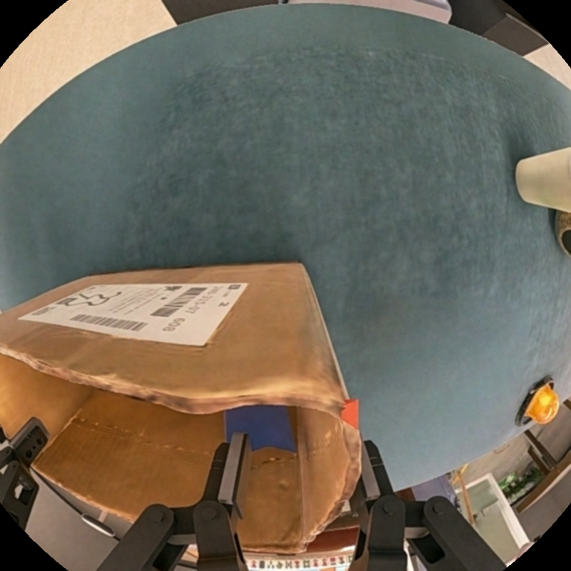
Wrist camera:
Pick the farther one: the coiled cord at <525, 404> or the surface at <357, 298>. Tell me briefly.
The coiled cord at <525, 404> is farther.

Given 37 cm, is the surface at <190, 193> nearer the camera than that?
yes

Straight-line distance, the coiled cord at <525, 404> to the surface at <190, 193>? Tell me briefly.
Looks like 59.3 cm.

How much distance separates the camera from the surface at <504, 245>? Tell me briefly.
19.3 cm from the camera.

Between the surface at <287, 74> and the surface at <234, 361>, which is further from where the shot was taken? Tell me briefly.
That's the surface at <287, 74>.

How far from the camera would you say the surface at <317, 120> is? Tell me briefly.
I'd estimate 16.7 cm.

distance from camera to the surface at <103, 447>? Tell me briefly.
Roughly 13.3 cm.

